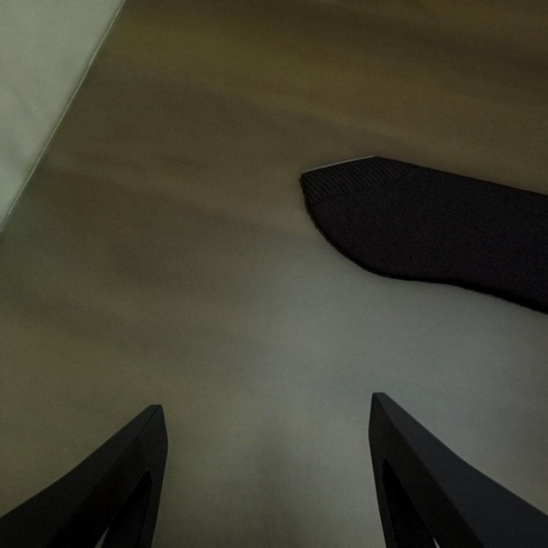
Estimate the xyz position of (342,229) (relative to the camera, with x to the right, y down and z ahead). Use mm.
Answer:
(32, -21, 208)

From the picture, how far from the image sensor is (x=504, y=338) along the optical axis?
7.74 inches

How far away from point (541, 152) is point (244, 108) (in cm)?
15.4

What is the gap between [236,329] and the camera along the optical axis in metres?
0.199

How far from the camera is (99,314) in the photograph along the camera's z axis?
202 millimetres

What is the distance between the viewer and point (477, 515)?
0.191 ft

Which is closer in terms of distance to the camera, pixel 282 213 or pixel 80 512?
pixel 80 512

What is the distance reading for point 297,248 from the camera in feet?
0.694

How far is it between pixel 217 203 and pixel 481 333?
0.136m

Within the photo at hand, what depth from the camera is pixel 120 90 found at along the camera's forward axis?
0.243 metres

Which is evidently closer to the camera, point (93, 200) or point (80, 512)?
point (80, 512)

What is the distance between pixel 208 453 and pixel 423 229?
0.135 metres

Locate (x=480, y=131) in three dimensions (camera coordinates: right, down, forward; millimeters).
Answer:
(107, -74, 232)

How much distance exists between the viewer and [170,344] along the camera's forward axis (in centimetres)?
19.7

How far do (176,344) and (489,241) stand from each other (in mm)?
147

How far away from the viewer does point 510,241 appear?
198mm

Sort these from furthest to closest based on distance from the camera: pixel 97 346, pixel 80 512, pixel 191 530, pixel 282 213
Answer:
pixel 282 213
pixel 97 346
pixel 191 530
pixel 80 512

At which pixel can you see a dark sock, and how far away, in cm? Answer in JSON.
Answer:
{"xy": [464, 222], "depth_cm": 20.2}
